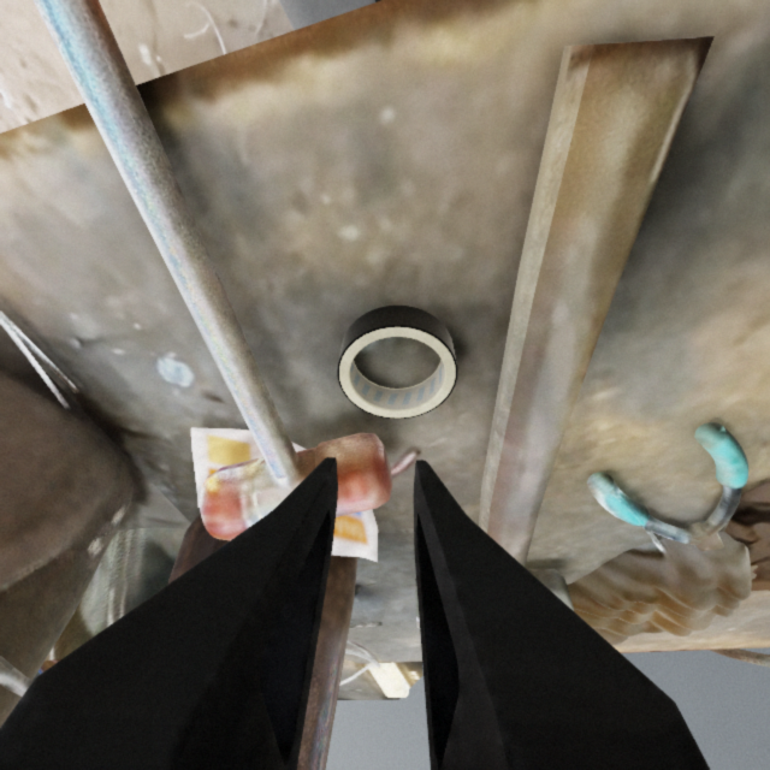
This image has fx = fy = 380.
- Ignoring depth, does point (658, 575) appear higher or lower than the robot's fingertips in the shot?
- lower
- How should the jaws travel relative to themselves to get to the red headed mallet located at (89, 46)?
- left 0.068 m, up 0.104 m and forward 0.031 m
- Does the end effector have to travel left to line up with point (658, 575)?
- no
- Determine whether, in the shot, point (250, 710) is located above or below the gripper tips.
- below
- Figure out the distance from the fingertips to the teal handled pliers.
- 0.187 m
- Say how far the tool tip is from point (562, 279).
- 0.078 m
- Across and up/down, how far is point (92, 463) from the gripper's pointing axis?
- left 0.160 m and down 0.063 m
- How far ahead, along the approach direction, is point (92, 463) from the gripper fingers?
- 0.073 m
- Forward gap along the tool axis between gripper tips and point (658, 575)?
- 0.074 m
